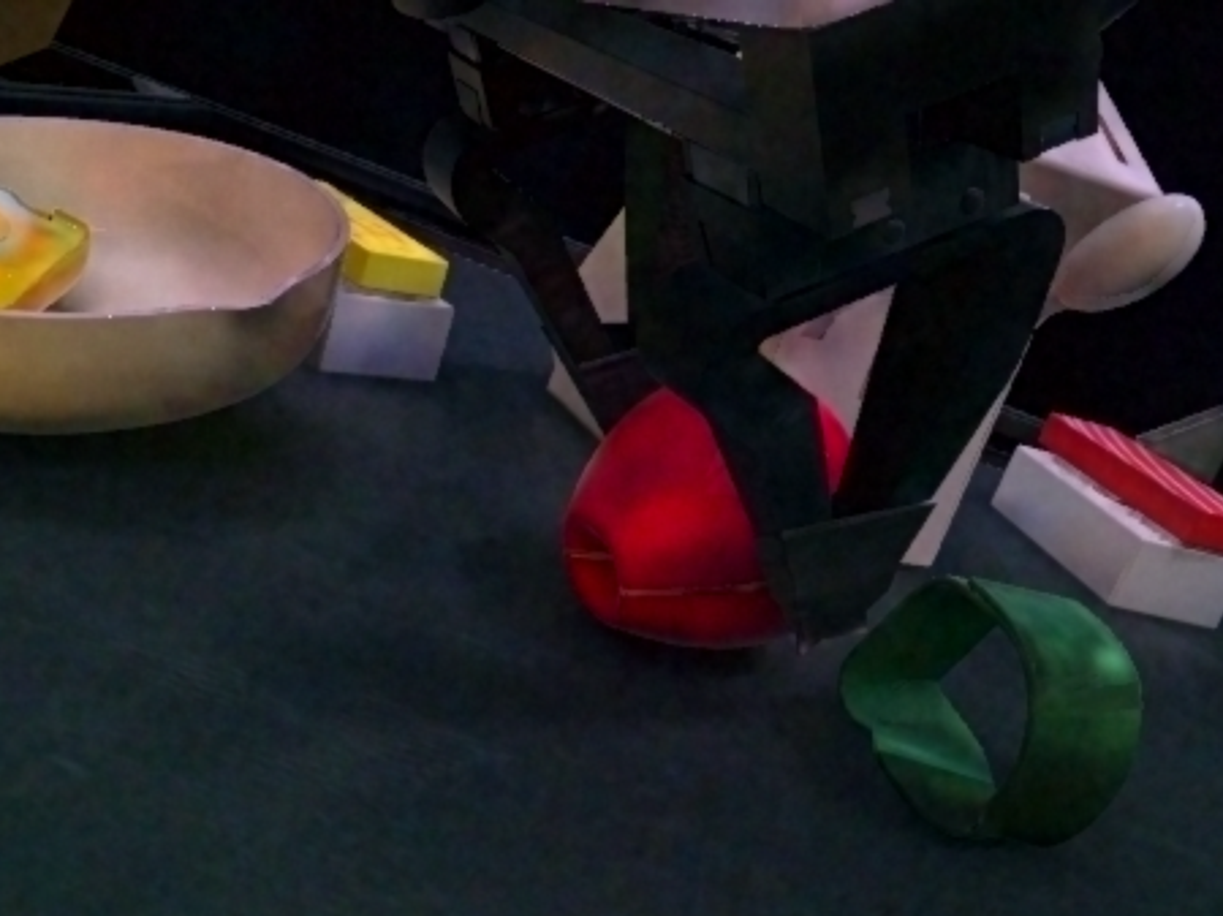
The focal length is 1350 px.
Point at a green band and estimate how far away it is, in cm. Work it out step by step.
Location: (955, 786)
Edges: (897, 604), (1103, 811)
Size in the image = √((1103 − 897)² + (811 − 604)²) = 292 px
Actual size ≈ 4.9 cm
Distance from the camera = focal length × actual size / size in the image = 1350 × 4.9 / 292 = 22.7 cm
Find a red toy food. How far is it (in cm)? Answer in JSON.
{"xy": [591, 572], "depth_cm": 25.2}
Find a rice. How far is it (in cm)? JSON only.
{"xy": [1159, 588], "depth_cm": 36.9}
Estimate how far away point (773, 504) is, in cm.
19.5
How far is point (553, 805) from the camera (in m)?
0.196
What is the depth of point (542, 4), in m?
0.214
